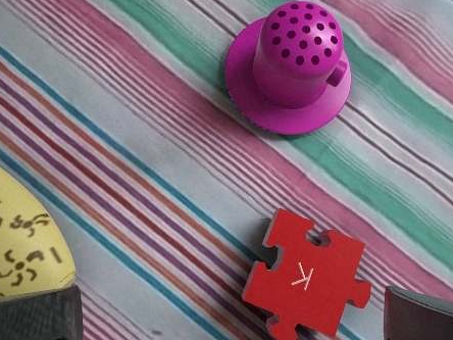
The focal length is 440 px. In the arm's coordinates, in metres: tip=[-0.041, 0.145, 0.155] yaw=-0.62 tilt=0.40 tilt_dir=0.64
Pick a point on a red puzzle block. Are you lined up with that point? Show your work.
Red puzzle block: pixel (320, 276)
Going straight down, the gripper lands at: (224, 285)
Gap right in the picture ~ 0.036 m
Gap up in the picture ~ 0.005 m
Picture right, in the arm's axes = (cos(yaw), sin(yaw)) = (cos(-0.62), sin(-0.62)) = (0.814, -0.581)
Picture up, in the arm's axes = (-sin(yaw), cos(yaw)) = (0.581, 0.814)
Move = gap right * picture right + gap up * picture up = 0.036 * (0.814, -0.581) + 0.005 * (0.581, 0.814) = (0.032, -0.017) m
New position = tip + move = (-0.041, 0.145) + (0.032, -0.017) = (-0.009, 0.128) m
Length of the move = sqrt(0.032**2 + (-0.017)**2) = 0.036 m
Lined up (within 0.02 m)? 0.036 >= 0.02, so no
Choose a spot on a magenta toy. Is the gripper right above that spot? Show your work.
Magenta toy: pixel (302, 90)
Going straight down, the gripper lands at: (224, 285)
Gap right in the picture ~ 0.028 m
Gap up in the picture ~ 0.074 m
Picture right, in the arm's axes = (cos(yaw), sin(yaw)) = (cos(-0.62), sin(-0.62)) = (0.814, -0.581)
Picture up, in the arm's axes = (-sin(yaw), cos(yaw)) = (0.581, 0.814)
Move = gap right * picture right + gap up * picture up = 0.028 * (0.814, -0.581) + 0.074 * (0.581, 0.814) = (0.066, 0.044) m
New position = tip + move = (-0.041, 0.145) + (0.066, 0.044) = (0.025, 0.189) m
Length of the move = sqrt(0.066**2 + 0.044**2) = 0.079 m
Lined up (within 0.02 m)? 0.079 >= 0.02, so no
